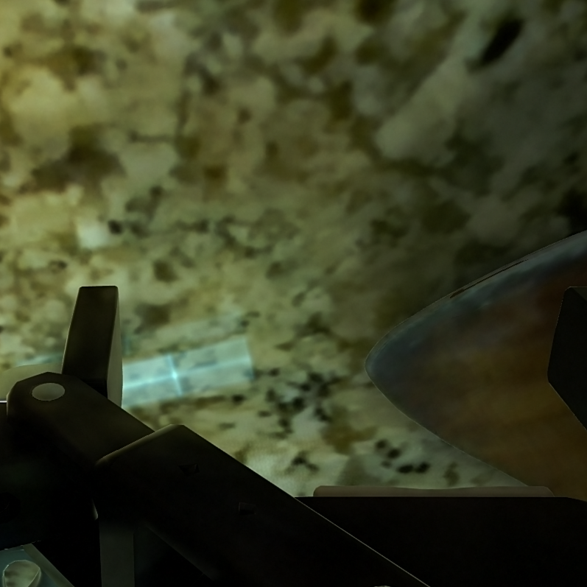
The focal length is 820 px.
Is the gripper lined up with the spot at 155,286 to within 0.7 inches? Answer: no
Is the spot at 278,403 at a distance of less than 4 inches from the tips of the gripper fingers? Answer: yes
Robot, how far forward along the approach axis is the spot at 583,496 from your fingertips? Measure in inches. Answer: ~2.0 inches
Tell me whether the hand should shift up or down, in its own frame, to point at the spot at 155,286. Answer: down
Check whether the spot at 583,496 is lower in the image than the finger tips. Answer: yes
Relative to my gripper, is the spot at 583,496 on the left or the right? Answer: right
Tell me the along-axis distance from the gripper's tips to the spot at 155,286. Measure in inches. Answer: ~1.3 inches
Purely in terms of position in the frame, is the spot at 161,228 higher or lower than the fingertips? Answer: higher
